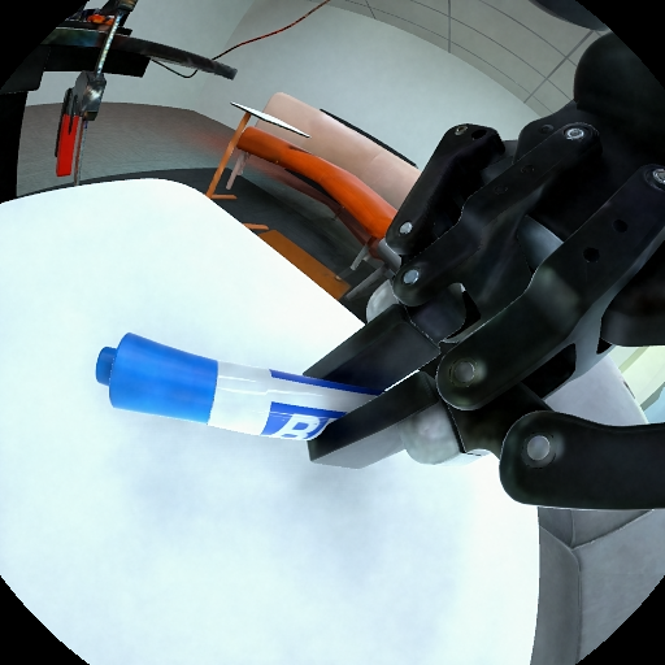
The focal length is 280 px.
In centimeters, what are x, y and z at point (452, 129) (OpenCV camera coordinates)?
(4.4, -7.4, 7.8)

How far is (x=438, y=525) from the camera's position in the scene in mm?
103

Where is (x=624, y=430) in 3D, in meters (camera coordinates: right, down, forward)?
(0.039, 0.013, 0.022)

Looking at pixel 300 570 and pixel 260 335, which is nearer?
pixel 300 570

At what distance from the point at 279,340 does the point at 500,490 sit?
0.545ft

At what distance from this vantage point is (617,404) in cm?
67.5

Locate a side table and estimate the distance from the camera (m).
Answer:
(224, 163), 1.239 m

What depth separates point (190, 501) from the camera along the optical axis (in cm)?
6.6

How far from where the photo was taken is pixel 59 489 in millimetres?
43

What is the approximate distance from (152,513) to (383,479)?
90 mm

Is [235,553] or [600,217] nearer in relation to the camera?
[600,217]

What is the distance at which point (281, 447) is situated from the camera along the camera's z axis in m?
0.096

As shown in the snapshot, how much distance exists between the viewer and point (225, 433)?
8.8cm

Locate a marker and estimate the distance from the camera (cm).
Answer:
(313, 405), 6.6 cm

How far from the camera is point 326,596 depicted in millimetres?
62

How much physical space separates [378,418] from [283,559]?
5.8cm

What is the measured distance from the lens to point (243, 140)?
57.78 inches

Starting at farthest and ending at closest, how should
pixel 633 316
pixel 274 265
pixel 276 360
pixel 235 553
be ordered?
pixel 274 265, pixel 276 360, pixel 235 553, pixel 633 316

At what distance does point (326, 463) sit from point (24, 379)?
0.103 meters
